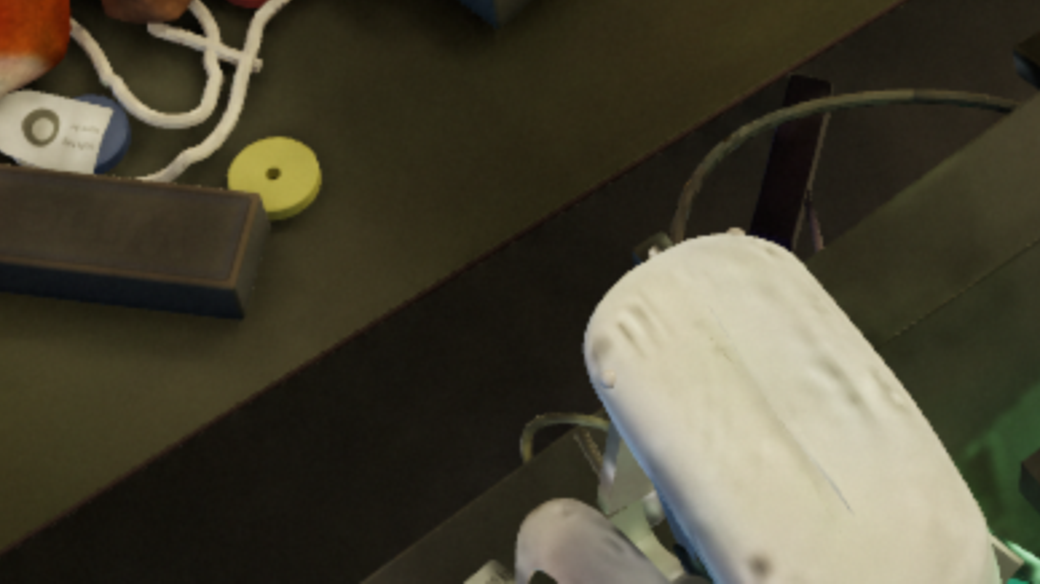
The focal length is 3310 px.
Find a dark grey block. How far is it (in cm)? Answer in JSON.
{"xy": [178, 255], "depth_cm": 138.5}
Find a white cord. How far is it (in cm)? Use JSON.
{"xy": [207, 44], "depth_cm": 146.9}
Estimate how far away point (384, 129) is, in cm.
145.1
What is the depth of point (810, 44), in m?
1.471
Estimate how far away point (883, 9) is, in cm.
148.1
